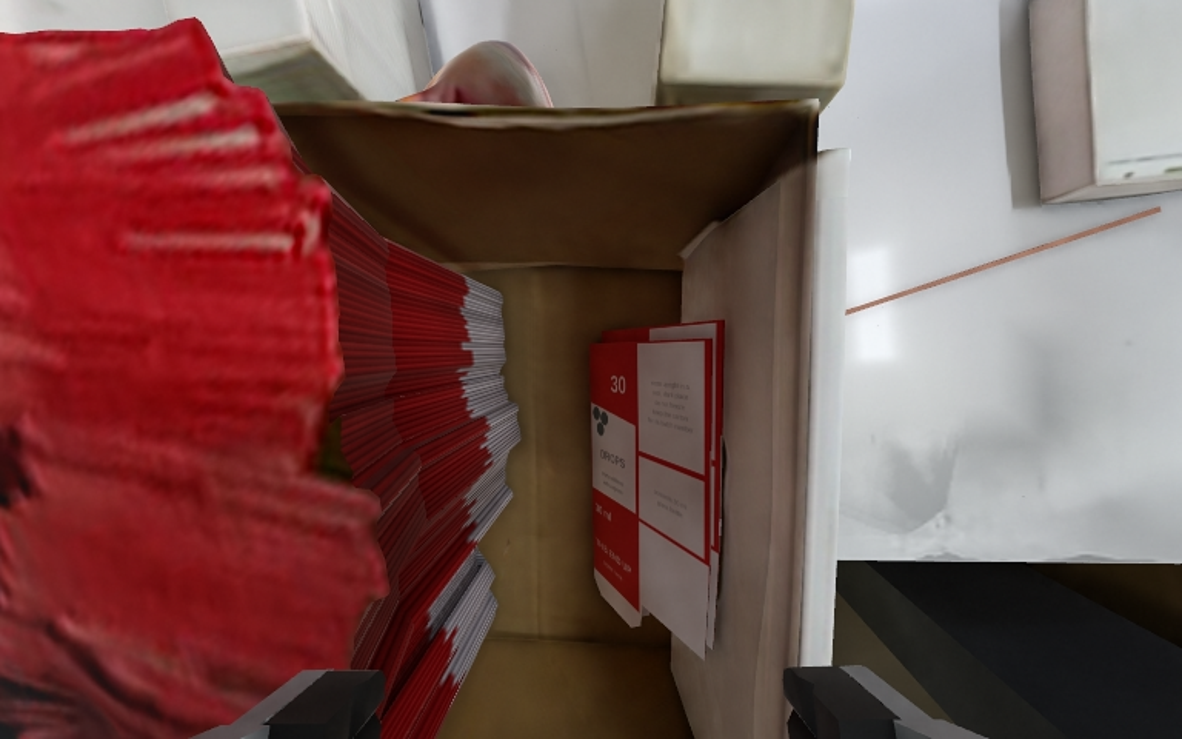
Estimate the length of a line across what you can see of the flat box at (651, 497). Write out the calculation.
Physical span ≈ 15.6 cm
Edges: (651, 340), (651, 612)
Apparent span = 612 − 340 = 272 px
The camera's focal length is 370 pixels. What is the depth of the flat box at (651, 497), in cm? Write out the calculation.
Distance = focal length × physical span / apparent span = 370 × 15.6 / 272 = 21.2 cm
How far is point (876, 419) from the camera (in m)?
0.252
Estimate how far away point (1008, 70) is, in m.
0.234
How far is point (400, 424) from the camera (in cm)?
14.2
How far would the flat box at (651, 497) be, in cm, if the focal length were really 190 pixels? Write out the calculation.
Distance = focal length × physical span / apparent span = 190 × 15.6 / 272 = 10.9 cm
